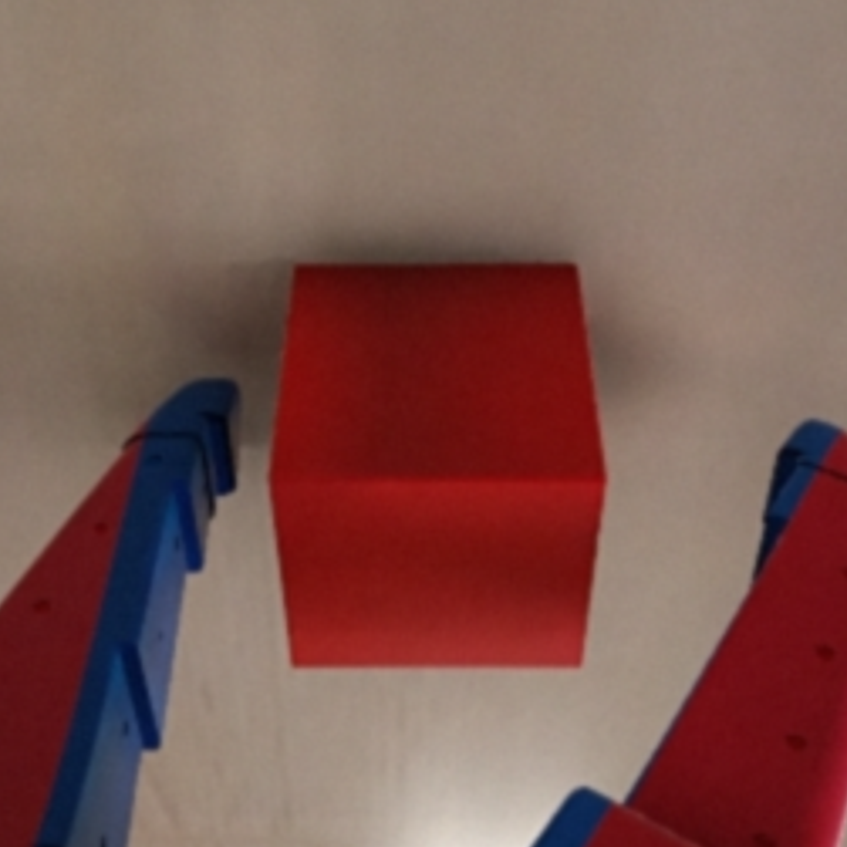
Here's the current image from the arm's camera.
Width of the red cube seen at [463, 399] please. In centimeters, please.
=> 3.0
